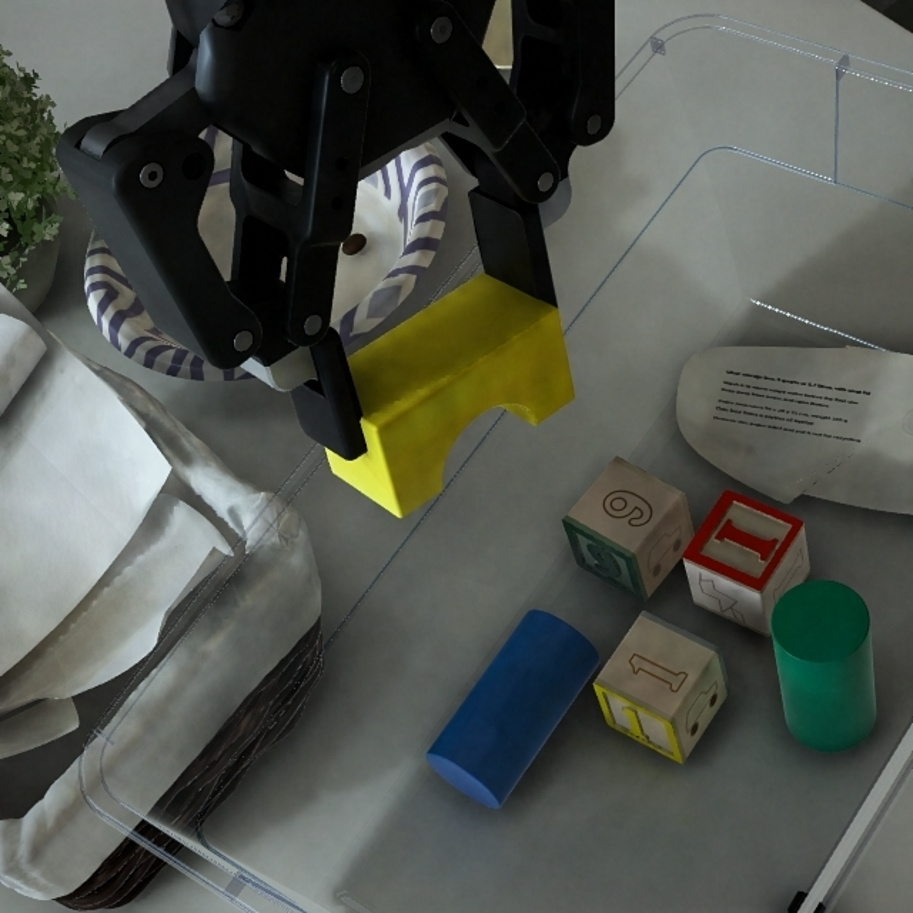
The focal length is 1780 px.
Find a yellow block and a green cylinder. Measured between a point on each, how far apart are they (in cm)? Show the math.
Yellow block: pixel (418, 414), depth: about 43.3 cm
Green cylinder: pixel (816, 615), depth: about 52.4 cm
Difference across the image: about 12.8 cm
Depth difference = 52.4 - 43.3 = 9.1 cm
Distance = sqrt(difference across the image^2 + depth difference^2) = sqrt(12.8^2 + 9.1^2) = 15.7 cm
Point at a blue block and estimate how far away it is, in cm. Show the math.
Pixel: (491, 755)
Opposite edges: (457, 788), (571, 627)
Size in the image = sqrt((571 - 457)^2 + (788 - 627)^2) = 197 px
Real size: about 6.4 cm
Distance from the camera = focal length * real size / size in the image = 1780 * 6.4 / 197 = 57.8 cm
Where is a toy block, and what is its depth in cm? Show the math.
Pixel: (755, 535)
Opposite edges: (721, 616), (771, 507)
Size in the image = sqrt((771 - 721)^2 + (616 - 507)^2) = 120 px
Real size: about 4.1 cm
Distance from the camera = focal length * real size / size in the image = 1780 * 4.1 / 120 = 60.8 cm
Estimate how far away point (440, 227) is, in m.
0.689
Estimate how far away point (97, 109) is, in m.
0.830
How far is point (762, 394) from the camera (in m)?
0.640
